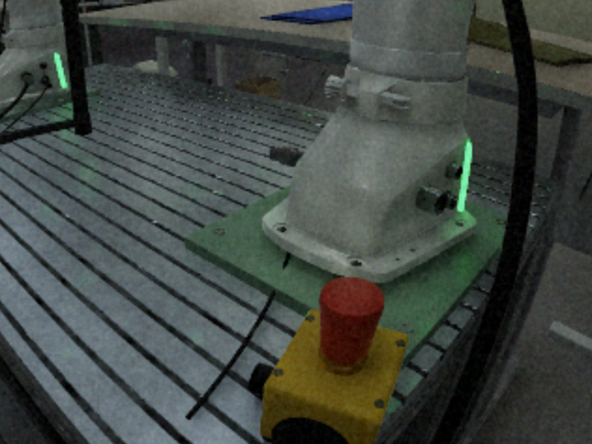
Depth comparison of the emergency stop button at 334,392 and pixel 177,130: the farther is pixel 177,130.
Depth comparison of pixel 167,148 and pixel 561,373: the farther is pixel 561,373.
Depth comparison of pixel 283,266 and pixel 343,345: the farther is pixel 283,266.
Depth comparison of pixel 248,141 and pixel 551,373: the farther is pixel 551,373.
A straight line from the emergency stop button at 334,392 to pixel 248,141 would be 52.2 centimeters long.
Measured in 3D, the distance from pixel 283,266 to pixel 177,130 is 42.1 centimeters.
The Euclidean distance from pixel 167,148 to pixel 561,373 measures 129.6 centimeters.
